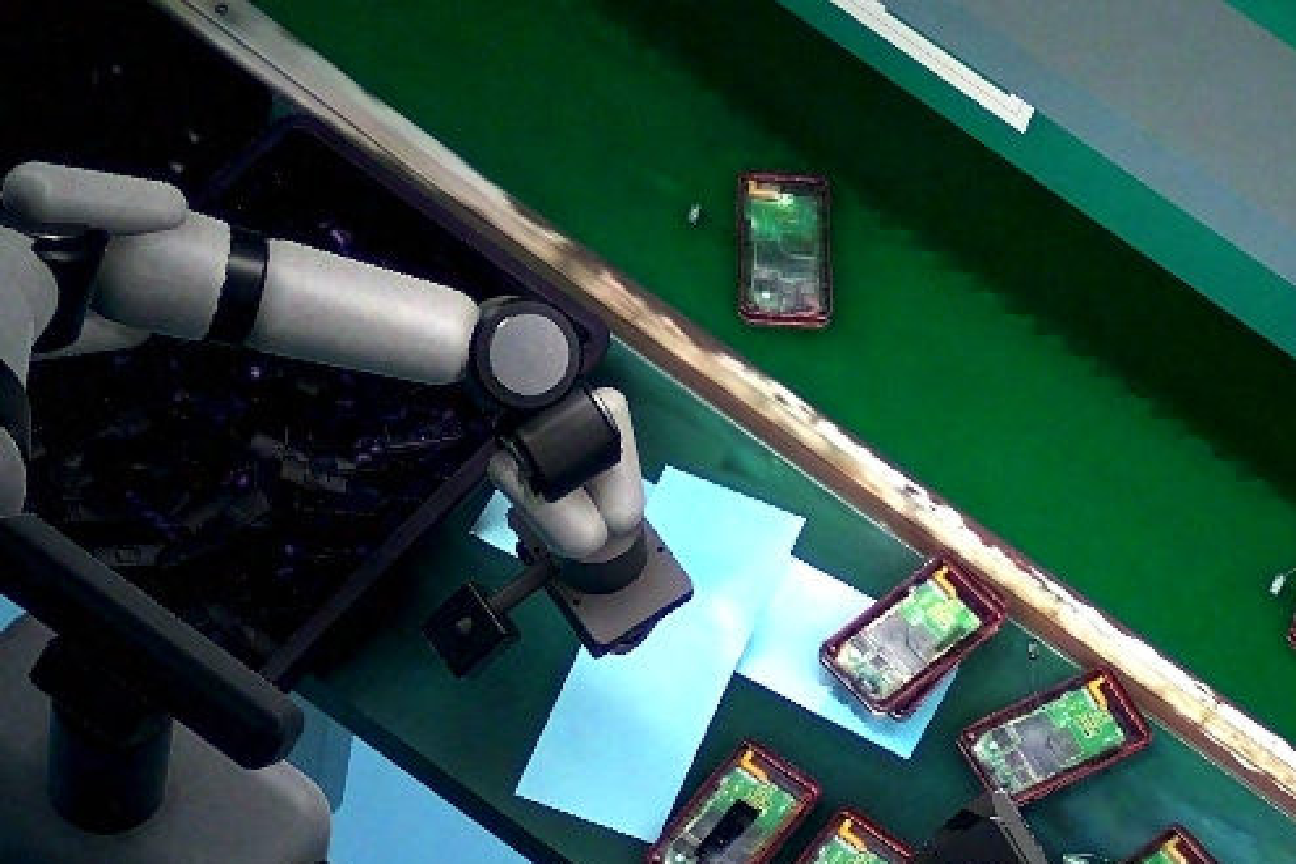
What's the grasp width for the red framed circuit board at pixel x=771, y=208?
Roughly 6 cm.
